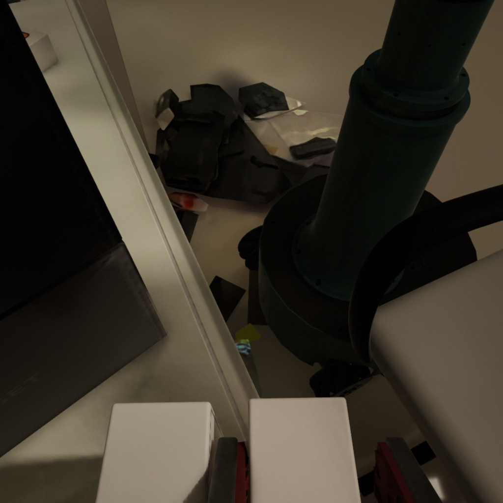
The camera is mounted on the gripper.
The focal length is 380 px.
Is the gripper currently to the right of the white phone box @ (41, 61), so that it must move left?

Yep

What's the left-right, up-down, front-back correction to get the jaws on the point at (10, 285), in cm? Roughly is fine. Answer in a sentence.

Shift 10 centimetres to the left, 4 centimetres up and 3 centimetres forward.

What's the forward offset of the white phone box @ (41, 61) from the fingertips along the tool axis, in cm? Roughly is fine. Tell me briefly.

Approx. 32 centimetres.

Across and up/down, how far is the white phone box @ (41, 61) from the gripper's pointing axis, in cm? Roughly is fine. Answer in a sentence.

The in-plane displacement from the gripper axis to the white phone box @ (41, 61) amounts to 23 centimetres to the left and 19 centimetres up.

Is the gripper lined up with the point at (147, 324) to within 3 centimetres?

Nope

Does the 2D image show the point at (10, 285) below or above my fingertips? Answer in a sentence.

The point at (10, 285) appears above the fingertips in the 2D image.

